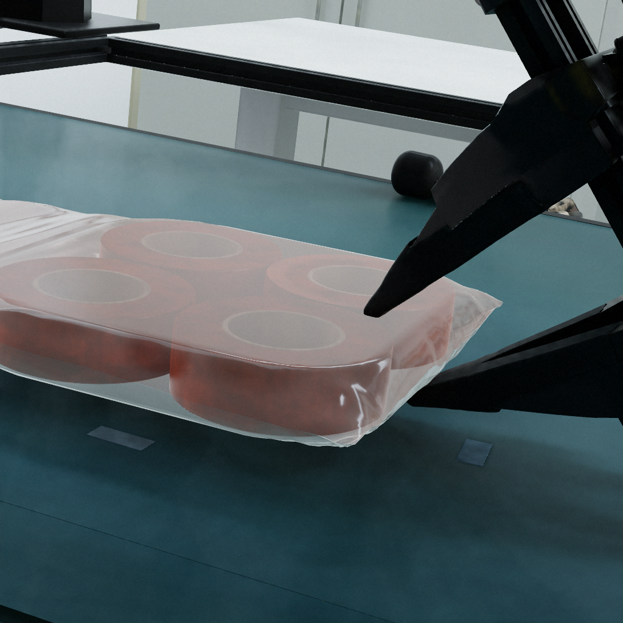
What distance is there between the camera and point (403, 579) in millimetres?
288

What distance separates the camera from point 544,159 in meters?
0.305

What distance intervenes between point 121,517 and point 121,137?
465mm

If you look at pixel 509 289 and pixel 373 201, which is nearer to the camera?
pixel 509 289

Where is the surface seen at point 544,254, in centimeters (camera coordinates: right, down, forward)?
(10.7, -2.6, 59.1)

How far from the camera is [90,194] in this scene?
596mm

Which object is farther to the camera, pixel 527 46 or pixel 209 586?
pixel 527 46

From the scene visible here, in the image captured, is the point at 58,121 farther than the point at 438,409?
Yes

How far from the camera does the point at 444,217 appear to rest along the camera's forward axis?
0.331m

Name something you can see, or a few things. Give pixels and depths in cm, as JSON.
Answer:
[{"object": "clear zip bag", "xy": [167, 288], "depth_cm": 37.1}]

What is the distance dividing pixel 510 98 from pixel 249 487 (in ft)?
0.378

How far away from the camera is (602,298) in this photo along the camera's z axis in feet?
1.742

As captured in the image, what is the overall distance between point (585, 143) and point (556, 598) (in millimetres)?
105

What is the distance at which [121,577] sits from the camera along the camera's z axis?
274mm

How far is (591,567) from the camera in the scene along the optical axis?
0.304m

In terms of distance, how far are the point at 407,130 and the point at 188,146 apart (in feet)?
3.084

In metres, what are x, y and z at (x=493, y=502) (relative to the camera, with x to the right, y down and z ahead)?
(0.047, 0.049, 0.331)

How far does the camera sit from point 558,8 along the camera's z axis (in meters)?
0.336
